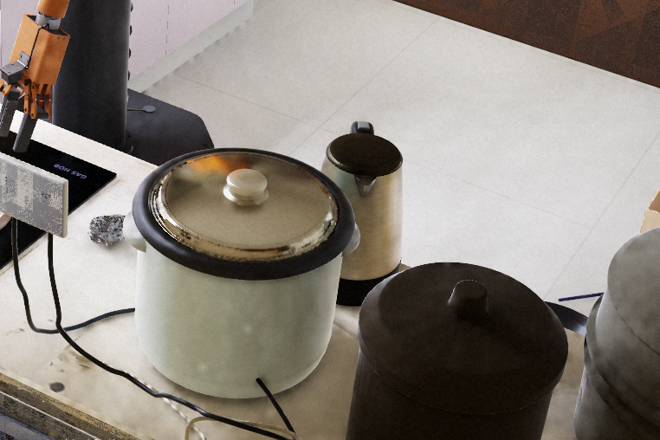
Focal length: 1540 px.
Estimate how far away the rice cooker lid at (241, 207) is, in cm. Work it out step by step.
Real size ≈ 25.3 cm
Edge pixels: (150, 207), (336, 207)
Apparent size = 336 − 150 = 186 px
Depth = focal length × real size ÷ apparent size = 1540 × 25.3 ÷ 186 = 209.5 cm
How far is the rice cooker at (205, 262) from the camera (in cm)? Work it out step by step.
Real size ≈ 30.2 cm
Edge pixels: (124, 238), (336, 302)
Apparent size = √((336 − 124)² + (302 − 238)²) = 221 px
Depth = focal length × real size ÷ apparent size = 1540 × 30.2 ÷ 221 = 210.4 cm
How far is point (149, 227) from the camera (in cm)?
204.7
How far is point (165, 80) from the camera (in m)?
4.397
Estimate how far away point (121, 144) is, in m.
3.302
